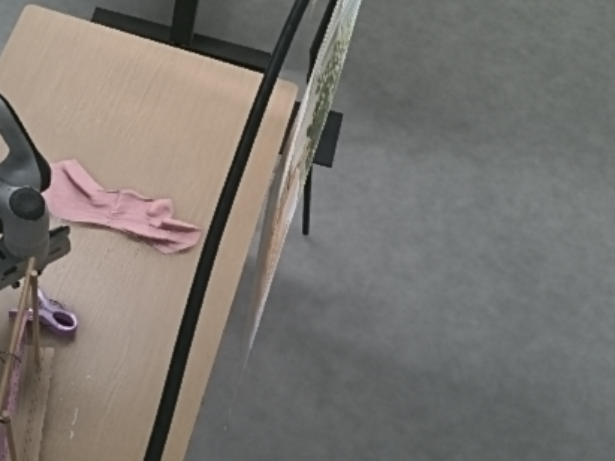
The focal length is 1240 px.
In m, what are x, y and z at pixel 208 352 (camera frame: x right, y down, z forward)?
(-0.213, 0.263, 2.671)

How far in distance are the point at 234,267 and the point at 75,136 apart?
0.500 m

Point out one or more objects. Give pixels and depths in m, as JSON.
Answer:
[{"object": "wooden rack", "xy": [35, 382], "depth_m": 2.538}, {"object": "pink towel", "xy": [150, 220], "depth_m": 2.816}]

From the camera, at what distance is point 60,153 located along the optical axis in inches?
113.18

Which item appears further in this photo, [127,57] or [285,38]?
[127,57]

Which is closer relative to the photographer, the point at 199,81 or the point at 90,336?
the point at 90,336

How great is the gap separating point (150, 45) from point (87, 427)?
104.7cm

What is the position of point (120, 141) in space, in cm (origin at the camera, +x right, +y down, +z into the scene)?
(-44.3, -21.2, 292.7)

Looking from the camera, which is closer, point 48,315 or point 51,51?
point 48,315

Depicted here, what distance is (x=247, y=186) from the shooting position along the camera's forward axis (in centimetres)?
292.9

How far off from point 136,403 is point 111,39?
0.995 m

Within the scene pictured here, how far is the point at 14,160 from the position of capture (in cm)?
242.2

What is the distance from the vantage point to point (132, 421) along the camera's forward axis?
254.9 centimetres

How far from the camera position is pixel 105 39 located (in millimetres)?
3086

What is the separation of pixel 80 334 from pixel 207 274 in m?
1.129

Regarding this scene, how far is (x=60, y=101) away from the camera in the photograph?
2957mm

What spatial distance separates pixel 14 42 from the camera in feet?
9.925

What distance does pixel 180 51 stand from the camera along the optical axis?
3.112 meters
